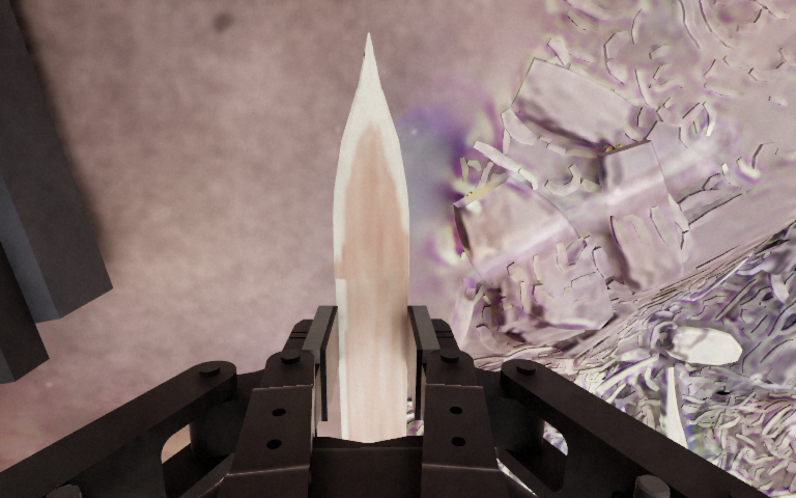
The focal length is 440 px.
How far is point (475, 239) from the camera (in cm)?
21.9
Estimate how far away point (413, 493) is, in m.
0.07
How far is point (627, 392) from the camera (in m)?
0.37
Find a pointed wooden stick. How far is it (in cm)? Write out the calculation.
Location: (375, 374)
Edge pixels: (333, 238), (409, 238)
Span in pixels = 409 - 333 = 76 px
Actual span ≈ 2.5 cm
Depth = focal length * actual span / span in pixels = 440 * 2.5 / 76 = 14.5 cm
